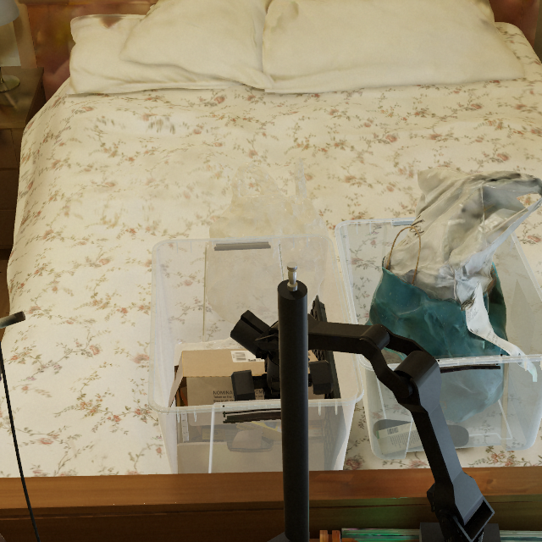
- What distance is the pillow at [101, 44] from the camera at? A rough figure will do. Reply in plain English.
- By my estimate, the pillow at [101, 44] is 336 cm from the camera.
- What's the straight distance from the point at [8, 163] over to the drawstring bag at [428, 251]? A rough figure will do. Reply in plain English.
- The straight-line distance between the point at [8, 163] and the drawstring bag at [428, 251] is 199 cm.
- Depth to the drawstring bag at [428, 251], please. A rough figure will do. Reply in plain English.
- From the viewpoint of this photo, the drawstring bag at [428, 251] is 211 cm away.
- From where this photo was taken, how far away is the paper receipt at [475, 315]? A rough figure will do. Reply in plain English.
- From the viewpoint of this photo, the paper receipt at [475, 315] is 211 cm away.
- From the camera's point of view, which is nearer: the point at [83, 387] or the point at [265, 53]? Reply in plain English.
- Looking at the point at [83, 387] and the point at [265, 53], what sits nearer the lens is the point at [83, 387].
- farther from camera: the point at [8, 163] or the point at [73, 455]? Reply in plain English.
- Between the point at [8, 163] and the point at [73, 455], the object deeper in the scene is the point at [8, 163].
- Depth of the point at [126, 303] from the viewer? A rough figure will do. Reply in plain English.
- In camera coordinates, the point at [126, 303] has a depth of 250 cm.
